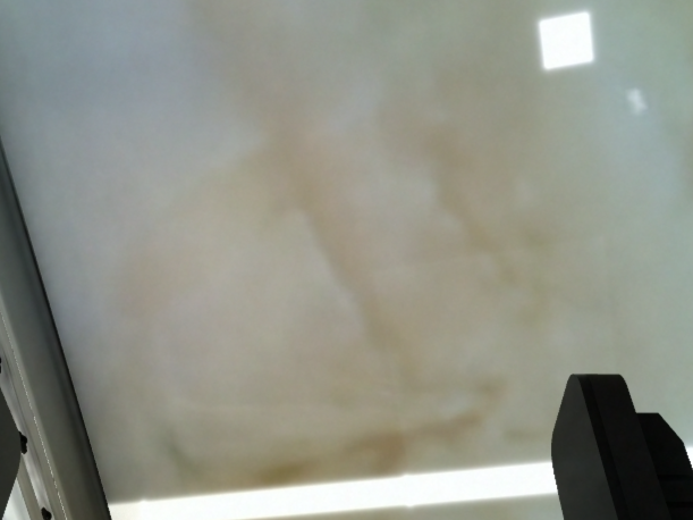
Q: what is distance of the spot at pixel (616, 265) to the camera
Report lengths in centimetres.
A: 38.6 cm
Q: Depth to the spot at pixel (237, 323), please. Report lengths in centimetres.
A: 40.7 cm
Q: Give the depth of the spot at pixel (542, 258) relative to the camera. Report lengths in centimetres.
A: 38.7 cm
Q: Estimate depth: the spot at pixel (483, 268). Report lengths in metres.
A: 0.391 m
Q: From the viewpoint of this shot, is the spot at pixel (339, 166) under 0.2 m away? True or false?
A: False
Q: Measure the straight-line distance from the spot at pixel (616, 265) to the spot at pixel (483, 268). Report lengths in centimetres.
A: 6.0 cm
